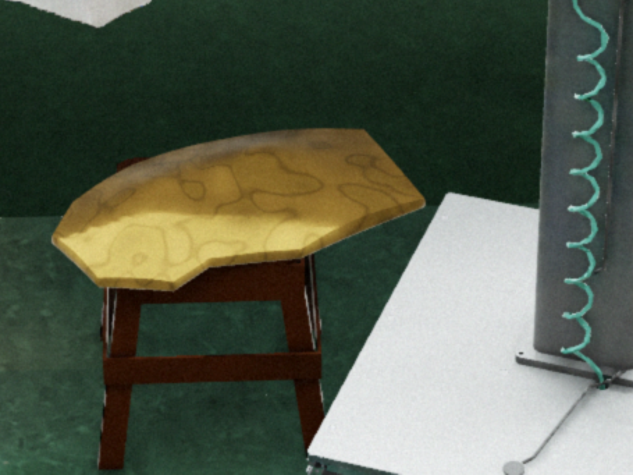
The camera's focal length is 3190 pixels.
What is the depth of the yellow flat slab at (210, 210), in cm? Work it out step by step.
Physical span ~ 51.1 cm
Edge pixels: (59, 249), (394, 163)
Apparent span = sqrt((394 - 59)**2 + (249 - 163)**2) = 346 px
Depth = focal length * physical span / apparent span = 3190 * 51.1 / 346 = 471.1 cm
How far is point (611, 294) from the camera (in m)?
4.072
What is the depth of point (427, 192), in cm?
521.1
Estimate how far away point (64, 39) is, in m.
5.610
